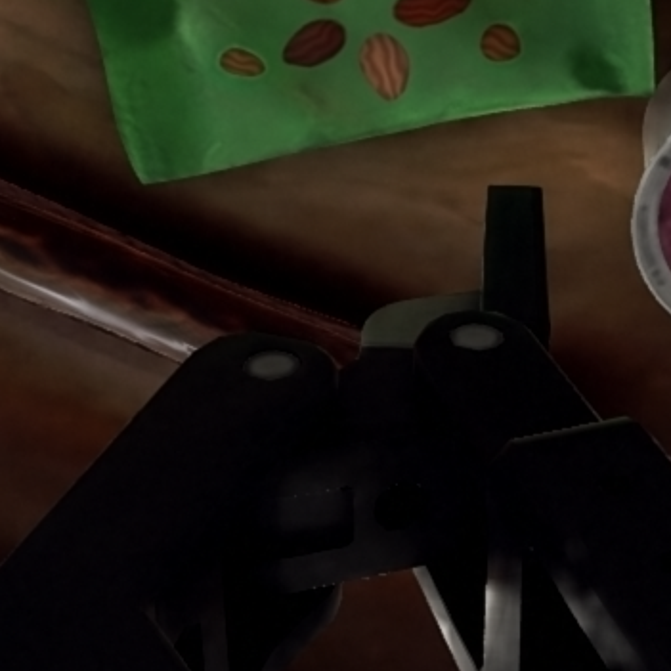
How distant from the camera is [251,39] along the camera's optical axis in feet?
0.773

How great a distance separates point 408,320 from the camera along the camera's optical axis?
0.440 ft

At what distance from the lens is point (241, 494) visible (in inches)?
4.14

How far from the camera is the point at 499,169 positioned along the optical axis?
0.874 ft

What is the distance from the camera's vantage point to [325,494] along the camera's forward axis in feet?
0.392

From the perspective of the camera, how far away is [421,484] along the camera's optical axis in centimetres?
11.9

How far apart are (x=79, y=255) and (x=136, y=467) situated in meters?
0.170

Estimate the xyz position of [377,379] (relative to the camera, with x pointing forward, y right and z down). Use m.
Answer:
(0.124, 0.004, 0.004)

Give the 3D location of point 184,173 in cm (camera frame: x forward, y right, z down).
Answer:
(25.6, -3.0, -3.2)

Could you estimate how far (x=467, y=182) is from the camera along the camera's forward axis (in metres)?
0.269

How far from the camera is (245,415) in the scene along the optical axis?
0.109 meters

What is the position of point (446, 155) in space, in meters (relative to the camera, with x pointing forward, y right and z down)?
(0.266, 0.023, -0.037)

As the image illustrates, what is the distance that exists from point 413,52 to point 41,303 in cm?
9.8

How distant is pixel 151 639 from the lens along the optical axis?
8.7cm

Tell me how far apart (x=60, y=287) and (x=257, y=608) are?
0.523ft
